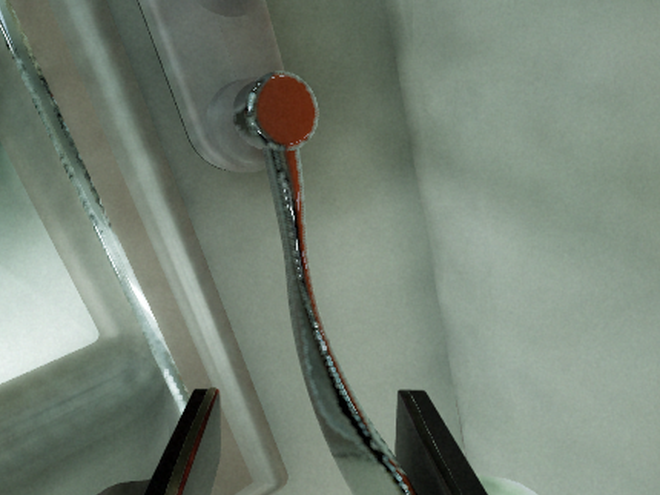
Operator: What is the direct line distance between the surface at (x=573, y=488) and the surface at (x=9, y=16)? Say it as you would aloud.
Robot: Three hundred thirteen millimetres.
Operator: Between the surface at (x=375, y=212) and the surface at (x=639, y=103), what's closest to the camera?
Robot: The surface at (x=639, y=103).
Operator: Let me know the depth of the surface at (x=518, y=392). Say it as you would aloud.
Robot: Two hundred millimetres.
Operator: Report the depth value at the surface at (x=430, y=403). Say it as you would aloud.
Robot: Ninety-three millimetres.
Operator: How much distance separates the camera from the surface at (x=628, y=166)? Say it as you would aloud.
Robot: One hundred eleven millimetres.
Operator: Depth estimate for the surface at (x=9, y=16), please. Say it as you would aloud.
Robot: Eighty-eight millimetres.
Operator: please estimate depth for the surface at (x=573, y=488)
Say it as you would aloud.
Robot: One hundred ninety-eight millimetres.
